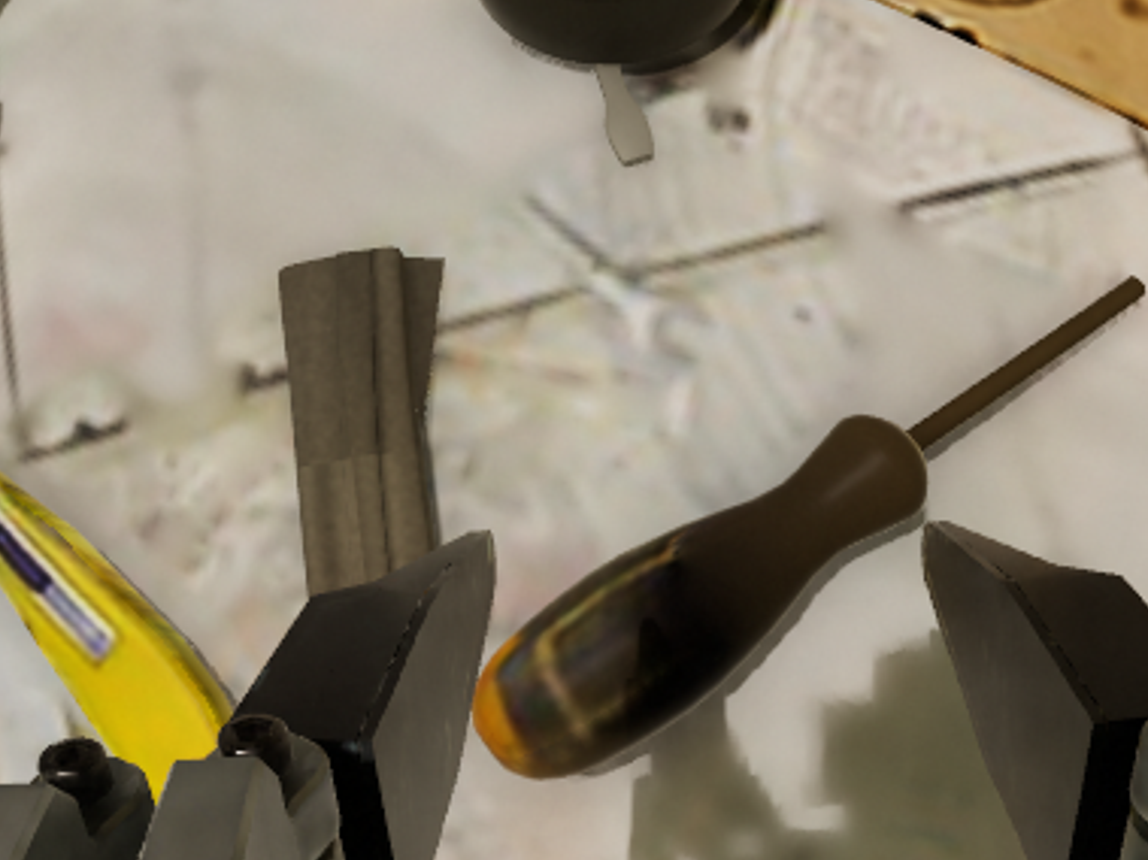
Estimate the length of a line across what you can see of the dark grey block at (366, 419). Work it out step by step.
Physical size ≈ 3.1 cm
Endpoints: (290, 426), (423, 414)
Apparent size = √((423 - 290)² + (426 - 414)²) = 134 px
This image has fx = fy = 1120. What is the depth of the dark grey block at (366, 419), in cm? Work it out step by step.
Depth = focal length × physical size / apparent size = 1120 × 3.1 / 134 = 25.9 cm
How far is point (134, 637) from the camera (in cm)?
24.0
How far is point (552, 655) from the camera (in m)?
0.219
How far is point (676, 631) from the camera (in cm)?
21.8
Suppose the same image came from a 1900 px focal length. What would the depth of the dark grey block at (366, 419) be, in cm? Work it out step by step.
Depth = focal length × physical size / apparent size = 1900 × 3.1 / 134 = 44.0 cm
